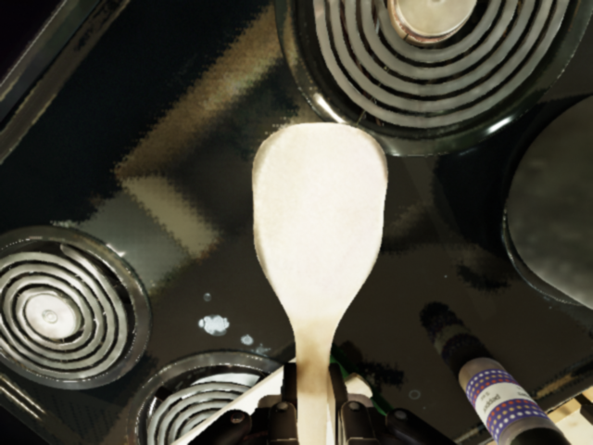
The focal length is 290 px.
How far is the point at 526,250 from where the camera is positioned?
224 millimetres

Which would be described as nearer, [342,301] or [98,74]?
[342,301]

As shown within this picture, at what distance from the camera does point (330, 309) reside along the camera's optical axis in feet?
0.492

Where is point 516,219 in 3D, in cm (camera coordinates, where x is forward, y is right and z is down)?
(22.4, 17.2, -0.3)

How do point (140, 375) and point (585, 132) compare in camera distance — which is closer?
point (585, 132)

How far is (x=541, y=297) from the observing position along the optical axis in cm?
27.0

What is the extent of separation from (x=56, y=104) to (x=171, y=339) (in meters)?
0.246

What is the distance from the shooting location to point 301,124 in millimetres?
124

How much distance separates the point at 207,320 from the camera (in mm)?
295

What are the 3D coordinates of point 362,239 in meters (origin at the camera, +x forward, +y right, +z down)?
(0.138, 0.032, 0.008)

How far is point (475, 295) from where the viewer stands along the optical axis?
0.897 ft

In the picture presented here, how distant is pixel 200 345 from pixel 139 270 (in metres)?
0.101

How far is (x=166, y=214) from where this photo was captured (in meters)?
0.270

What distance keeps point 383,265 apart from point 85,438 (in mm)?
405

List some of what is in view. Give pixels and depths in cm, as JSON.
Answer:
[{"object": "light wooden spoon", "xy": [302, 239], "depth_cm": 14.2}, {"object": "small spice bottle", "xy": [512, 404], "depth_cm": 23.3}]

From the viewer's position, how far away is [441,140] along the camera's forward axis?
0.779ft

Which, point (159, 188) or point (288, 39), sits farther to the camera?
point (159, 188)

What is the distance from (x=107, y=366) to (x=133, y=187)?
0.193m
